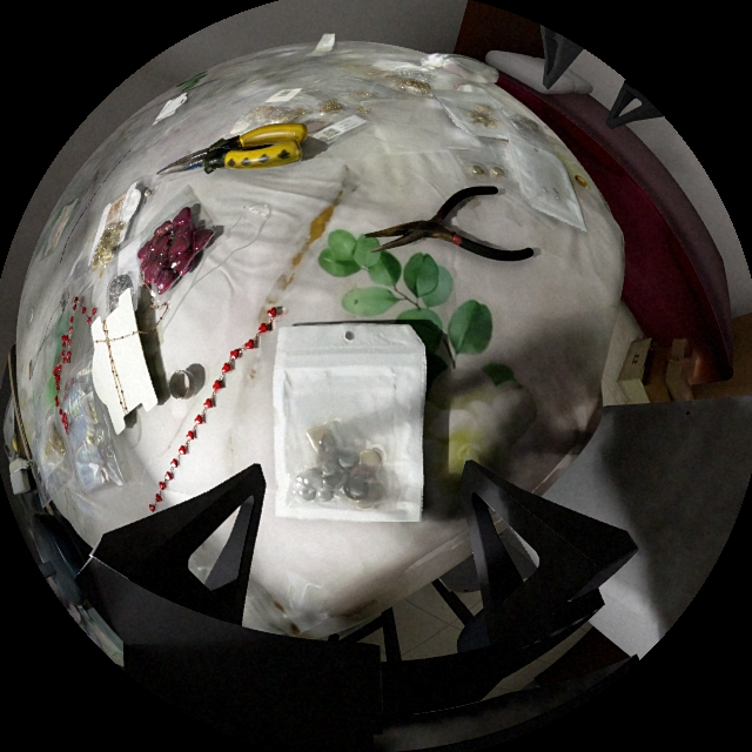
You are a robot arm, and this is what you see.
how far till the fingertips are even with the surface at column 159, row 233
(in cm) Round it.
9 centimetres in the pointing direction.

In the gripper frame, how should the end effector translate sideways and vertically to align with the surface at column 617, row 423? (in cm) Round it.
You'd move 25 centimetres right and 4 centimetres down.

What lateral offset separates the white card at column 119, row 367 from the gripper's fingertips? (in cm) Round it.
Close to 17 centimetres left.

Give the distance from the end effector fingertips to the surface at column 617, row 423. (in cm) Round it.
Estimated at 26 centimetres.

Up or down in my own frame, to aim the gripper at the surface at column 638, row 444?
Move down.

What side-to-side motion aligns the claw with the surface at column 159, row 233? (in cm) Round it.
My estimate is 15 centimetres left.

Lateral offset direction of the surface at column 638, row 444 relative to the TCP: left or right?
Right.

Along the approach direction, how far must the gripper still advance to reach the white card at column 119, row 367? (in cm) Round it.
Still 4 centimetres.

